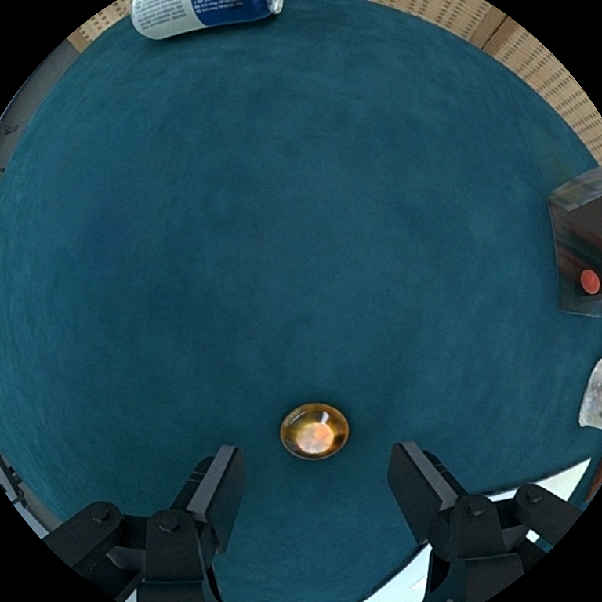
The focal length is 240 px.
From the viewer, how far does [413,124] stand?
3.96 inches

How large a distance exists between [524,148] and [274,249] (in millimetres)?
202

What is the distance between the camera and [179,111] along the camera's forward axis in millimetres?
101

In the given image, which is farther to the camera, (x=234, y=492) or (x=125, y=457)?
(x=125, y=457)

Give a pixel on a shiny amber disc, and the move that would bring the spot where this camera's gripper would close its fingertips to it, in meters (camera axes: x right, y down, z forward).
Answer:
(310, 440), offset (-0.003, -0.003, 0.018)

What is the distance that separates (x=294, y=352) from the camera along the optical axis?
102mm

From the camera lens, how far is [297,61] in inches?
3.95

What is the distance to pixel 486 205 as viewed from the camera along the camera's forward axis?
0.101 metres

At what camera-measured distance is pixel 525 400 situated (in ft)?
0.335

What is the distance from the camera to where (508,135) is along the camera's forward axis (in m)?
0.100

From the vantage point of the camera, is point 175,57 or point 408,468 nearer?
point 408,468

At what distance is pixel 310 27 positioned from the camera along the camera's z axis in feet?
0.327

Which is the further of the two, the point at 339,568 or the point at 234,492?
the point at 339,568

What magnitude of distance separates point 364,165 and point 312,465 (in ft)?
0.490

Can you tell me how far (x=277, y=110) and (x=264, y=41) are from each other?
83mm

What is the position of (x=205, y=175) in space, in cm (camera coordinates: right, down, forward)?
(-4.6, -6.1, 10.1)

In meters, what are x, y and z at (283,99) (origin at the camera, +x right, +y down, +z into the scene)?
(-0.010, -0.110, 0.101)

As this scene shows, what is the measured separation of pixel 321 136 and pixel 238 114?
48 millimetres
